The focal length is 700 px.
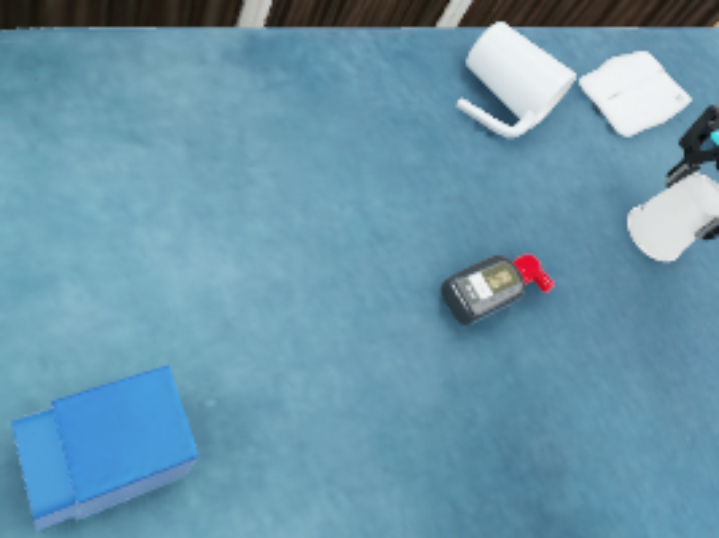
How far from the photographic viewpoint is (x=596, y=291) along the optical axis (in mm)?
737

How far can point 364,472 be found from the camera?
1.885ft

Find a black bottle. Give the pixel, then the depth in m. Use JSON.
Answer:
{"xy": [467, 291], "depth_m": 0.644}

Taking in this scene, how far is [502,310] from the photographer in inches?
27.01

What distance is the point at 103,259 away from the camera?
579mm

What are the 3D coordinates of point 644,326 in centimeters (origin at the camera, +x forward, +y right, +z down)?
(73.8, 30.4, 5.8)

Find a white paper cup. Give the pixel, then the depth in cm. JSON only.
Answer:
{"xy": [658, 216], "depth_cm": 75.6}

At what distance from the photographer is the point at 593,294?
2.409 feet

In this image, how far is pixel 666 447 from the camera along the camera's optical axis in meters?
0.680

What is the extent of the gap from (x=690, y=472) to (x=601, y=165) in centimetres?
35.4

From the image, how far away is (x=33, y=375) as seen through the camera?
526 millimetres

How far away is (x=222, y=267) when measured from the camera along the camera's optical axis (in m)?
0.609

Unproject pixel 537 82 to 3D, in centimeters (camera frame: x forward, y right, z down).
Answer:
(75.6, 20.0, -21.1)

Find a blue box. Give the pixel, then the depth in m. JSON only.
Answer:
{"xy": [60, 455], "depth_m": 0.451}

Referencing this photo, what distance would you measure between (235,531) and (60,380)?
0.544 feet

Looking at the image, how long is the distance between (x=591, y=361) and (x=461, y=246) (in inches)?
6.71

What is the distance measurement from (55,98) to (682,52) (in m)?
0.862
